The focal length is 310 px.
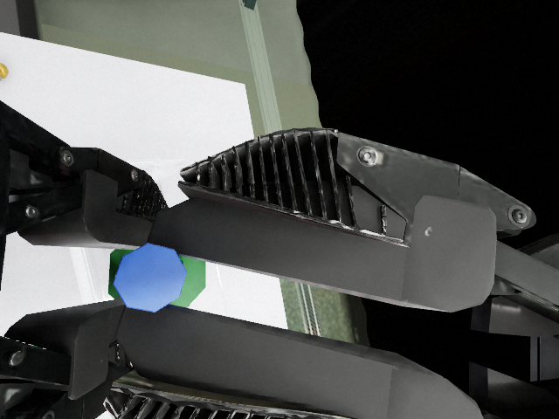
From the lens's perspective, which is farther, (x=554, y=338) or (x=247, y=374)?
(x=554, y=338)

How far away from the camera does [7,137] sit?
7.0 cm

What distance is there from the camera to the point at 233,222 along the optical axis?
80 mm

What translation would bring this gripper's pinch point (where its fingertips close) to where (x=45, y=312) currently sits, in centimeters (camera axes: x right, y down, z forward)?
(-1.5, 0.1, -7.3)

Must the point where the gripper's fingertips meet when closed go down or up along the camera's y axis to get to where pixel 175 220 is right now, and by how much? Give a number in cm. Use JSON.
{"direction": "up", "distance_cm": 3.5}

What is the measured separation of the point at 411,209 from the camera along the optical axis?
75 mm

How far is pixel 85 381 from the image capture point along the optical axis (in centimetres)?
10.6

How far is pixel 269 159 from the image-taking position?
0.09m

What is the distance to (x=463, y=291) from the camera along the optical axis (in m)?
0.07

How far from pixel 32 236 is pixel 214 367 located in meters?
0.09

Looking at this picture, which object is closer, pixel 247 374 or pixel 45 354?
pixel 247 374

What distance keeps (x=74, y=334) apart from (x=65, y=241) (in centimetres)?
3.5

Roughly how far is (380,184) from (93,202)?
102 millimetres

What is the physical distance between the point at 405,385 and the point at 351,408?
12mm

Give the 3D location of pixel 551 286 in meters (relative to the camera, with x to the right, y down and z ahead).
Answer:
(0.063, 0.018, 0.071)

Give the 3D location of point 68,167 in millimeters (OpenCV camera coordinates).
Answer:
(-73, -15, 106)

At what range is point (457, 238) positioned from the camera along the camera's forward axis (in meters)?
0.07

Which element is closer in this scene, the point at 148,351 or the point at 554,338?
the point at 148,351

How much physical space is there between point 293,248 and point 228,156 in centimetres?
2.9

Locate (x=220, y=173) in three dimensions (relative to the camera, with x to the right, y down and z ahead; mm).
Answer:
(-17, -10, 87)

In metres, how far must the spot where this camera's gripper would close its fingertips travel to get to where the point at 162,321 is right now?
0.12

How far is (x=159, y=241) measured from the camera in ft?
0.27

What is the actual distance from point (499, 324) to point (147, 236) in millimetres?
152

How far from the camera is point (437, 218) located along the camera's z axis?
0.07 meters
